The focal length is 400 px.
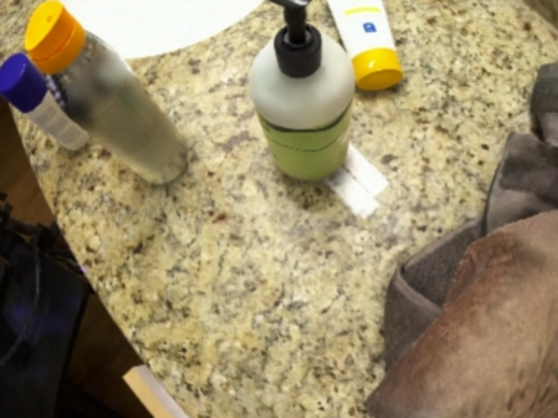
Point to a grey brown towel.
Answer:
(542, 311)

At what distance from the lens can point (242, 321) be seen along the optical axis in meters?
0.317

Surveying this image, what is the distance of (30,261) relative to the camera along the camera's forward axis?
1.592 ft

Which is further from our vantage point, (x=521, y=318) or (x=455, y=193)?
(x=455, y=193)

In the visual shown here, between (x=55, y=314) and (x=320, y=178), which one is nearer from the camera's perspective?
(x=320, y=178)

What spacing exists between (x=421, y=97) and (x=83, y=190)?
336 mm

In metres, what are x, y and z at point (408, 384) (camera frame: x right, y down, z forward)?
(0.062, 0.093, 0.187)

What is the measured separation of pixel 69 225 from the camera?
0.359 m

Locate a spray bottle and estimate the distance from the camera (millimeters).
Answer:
(66, 66), 195 millimeters

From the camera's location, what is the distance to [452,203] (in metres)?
0.316

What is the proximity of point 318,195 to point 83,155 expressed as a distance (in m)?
0.241

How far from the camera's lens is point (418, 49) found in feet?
1.174

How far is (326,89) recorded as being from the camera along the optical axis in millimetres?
221

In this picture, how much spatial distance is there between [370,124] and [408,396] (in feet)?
0.776

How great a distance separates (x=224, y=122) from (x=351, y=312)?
19.9 centimetres

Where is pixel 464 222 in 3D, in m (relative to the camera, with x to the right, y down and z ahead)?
(0.154, 0.013, 0.311)

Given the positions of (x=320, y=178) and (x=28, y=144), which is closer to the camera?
(x=320, y=178)

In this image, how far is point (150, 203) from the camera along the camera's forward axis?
35.2 cm

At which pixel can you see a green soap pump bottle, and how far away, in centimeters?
(302, 127), 23.6 centimeters

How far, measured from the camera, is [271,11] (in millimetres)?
390
